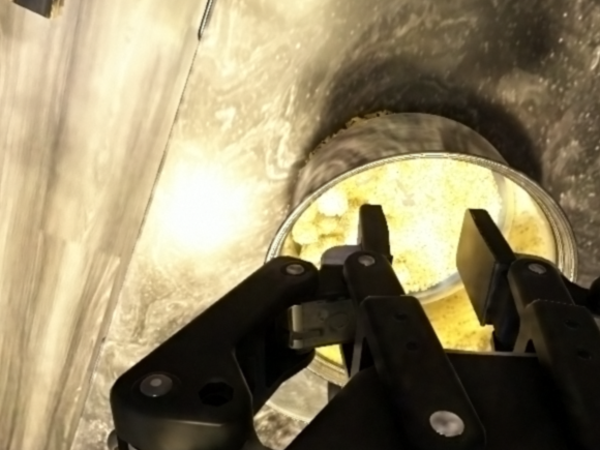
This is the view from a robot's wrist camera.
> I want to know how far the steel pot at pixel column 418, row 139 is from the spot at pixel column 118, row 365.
approx. 35.5 cm
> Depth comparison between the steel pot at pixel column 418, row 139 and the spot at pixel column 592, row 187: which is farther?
the spot at pixel column 592, row 187
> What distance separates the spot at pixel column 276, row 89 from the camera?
approx. 32.9 cm
